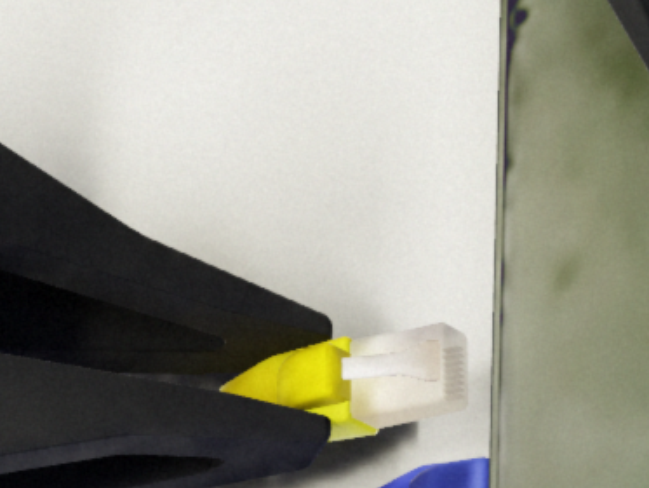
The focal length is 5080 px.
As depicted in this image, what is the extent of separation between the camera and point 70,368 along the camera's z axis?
0.70 m

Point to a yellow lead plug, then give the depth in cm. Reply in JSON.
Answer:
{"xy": [352, 389], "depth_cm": 72.5}

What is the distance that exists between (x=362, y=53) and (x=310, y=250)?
3.1 centimetres

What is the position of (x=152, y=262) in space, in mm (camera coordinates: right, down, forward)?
(-24, 3, 714)

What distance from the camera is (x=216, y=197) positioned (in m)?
0.77

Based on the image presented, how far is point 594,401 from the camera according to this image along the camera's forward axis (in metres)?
0.69

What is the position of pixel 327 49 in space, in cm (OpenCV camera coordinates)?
(0.1, -2.9, 76.9)

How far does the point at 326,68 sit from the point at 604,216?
7.9cm

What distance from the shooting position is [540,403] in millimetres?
700

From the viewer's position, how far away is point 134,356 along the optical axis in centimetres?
73.8

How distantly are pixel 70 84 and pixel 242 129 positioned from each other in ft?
0.12

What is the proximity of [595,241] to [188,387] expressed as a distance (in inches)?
2.39

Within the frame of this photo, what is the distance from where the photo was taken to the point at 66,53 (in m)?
0.80

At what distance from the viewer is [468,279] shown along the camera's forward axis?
2.438ft

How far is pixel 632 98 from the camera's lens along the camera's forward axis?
2.317ft
